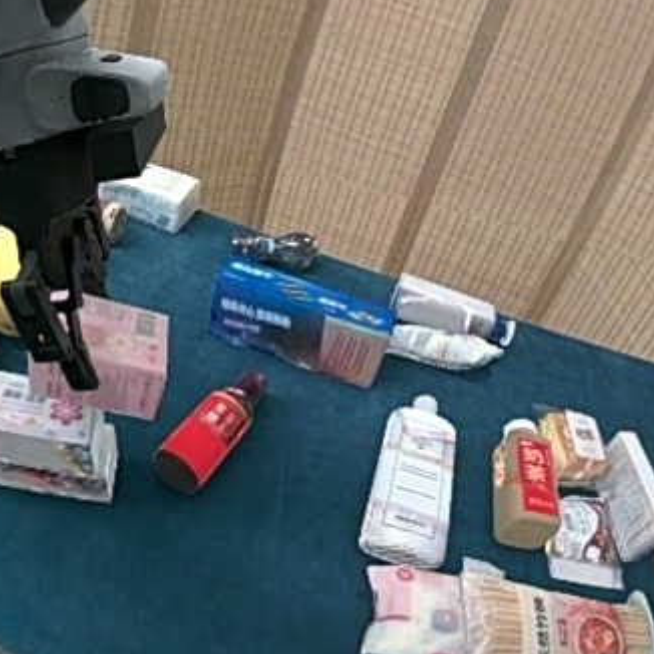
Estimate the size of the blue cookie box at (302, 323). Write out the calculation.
Real span ≈ 21.1 cm
Endpoints: (212, 292), (384, 351)
Span in the image = √((384 − 212)² + (351 − 292)²) = 182 px
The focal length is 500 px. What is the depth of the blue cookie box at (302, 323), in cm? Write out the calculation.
Distance from the camera = focal length × real span / span in the image = 500 × 21.1 / 182 = 58.0 cm
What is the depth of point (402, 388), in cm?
61.9
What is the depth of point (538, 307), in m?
1.555
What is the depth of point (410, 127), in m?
1.407
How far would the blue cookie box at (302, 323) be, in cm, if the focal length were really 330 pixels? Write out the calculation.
Distance from the camera = focal length × real span / span in the image = 330 × 21.1 / 182 = 38.3 cm
